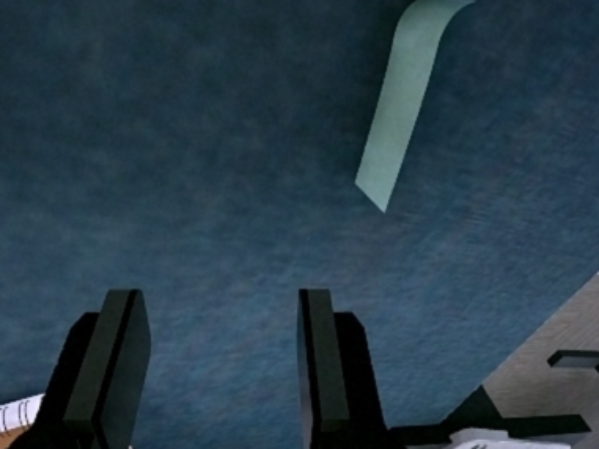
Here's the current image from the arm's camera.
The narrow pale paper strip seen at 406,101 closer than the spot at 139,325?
No.
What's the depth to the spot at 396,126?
About 18.3 cm.
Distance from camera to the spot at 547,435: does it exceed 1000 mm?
No.
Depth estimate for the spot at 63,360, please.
About 10.9 cm.
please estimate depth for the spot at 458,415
About 42.9 cm.
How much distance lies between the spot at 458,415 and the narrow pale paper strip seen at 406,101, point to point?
About 32.6 cm.
